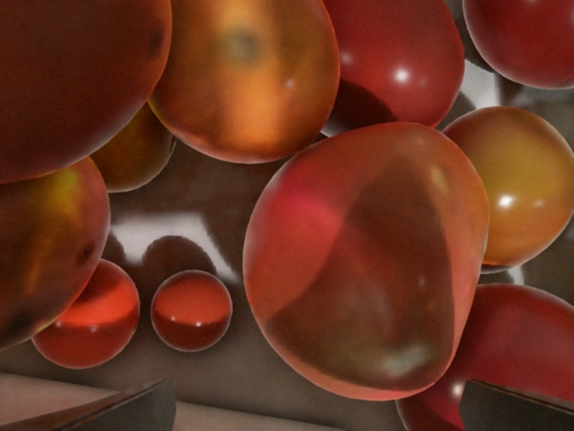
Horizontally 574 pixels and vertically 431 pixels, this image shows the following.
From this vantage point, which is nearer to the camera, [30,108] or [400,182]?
[30,108]

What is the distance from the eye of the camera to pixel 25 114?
0.08 meters

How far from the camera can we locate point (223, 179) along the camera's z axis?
0.695 ft

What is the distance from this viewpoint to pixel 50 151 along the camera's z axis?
0.09 m

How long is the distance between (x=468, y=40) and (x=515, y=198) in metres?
0.12

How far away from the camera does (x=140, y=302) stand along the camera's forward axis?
19.7 cm

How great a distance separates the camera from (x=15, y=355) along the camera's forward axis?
0.613 feet

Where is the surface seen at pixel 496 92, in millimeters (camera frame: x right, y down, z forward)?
(104, -61, 238)

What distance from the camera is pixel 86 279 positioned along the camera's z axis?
14.8 centimetres

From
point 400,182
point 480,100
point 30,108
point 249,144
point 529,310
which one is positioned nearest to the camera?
point 30,108

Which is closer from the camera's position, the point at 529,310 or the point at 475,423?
the point at 475,423

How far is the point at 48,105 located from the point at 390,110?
4.58 inches

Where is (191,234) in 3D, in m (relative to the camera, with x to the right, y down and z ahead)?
(-0.041, 0.008, 0.205)

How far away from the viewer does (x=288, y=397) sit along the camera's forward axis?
0.641 ft

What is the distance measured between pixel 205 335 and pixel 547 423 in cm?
11.8

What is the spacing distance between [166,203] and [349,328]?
11.3 centimetres

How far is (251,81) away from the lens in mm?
124

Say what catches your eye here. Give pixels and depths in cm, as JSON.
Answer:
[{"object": "large blemished red tomato", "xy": [329, 271], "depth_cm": 12.1}]
